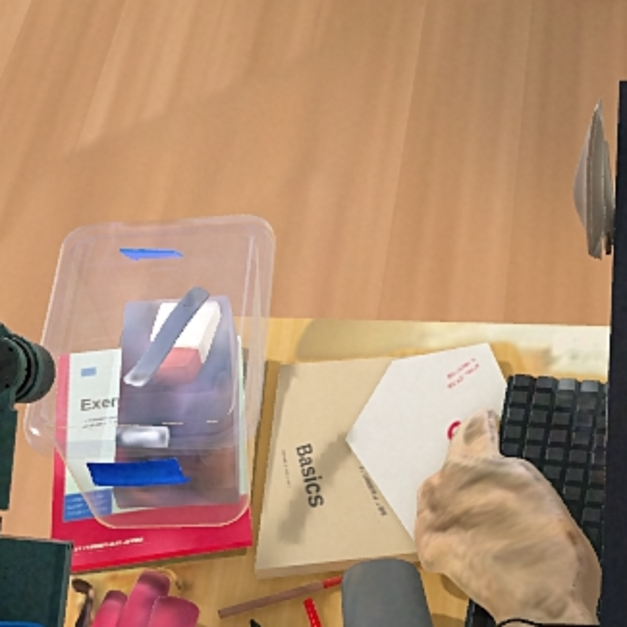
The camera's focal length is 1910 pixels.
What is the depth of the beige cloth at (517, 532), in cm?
168.5
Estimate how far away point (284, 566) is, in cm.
171.7
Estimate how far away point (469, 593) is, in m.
1.628
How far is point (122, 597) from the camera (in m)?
1.703
